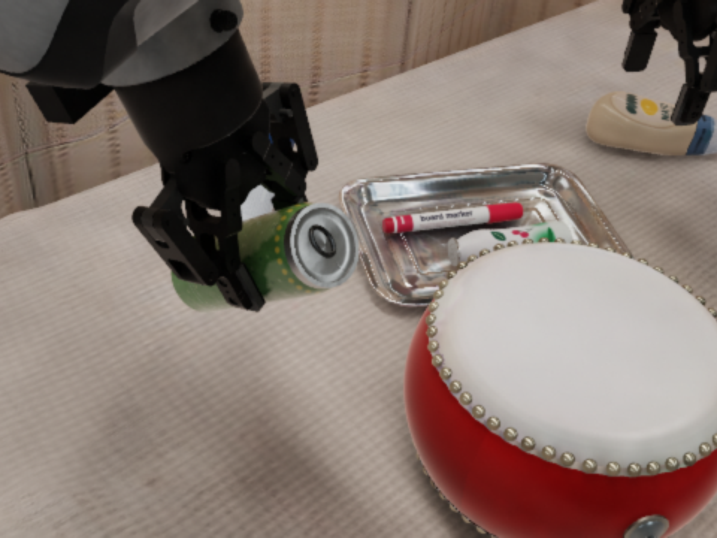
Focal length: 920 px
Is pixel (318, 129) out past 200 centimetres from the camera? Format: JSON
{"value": false}
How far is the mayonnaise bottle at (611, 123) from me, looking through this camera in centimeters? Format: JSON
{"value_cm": 102.7}
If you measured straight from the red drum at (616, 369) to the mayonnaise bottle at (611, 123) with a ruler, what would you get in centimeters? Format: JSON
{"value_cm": 47.9}
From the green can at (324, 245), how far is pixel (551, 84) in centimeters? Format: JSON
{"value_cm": 69.2}
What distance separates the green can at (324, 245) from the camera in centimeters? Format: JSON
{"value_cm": 54.3}
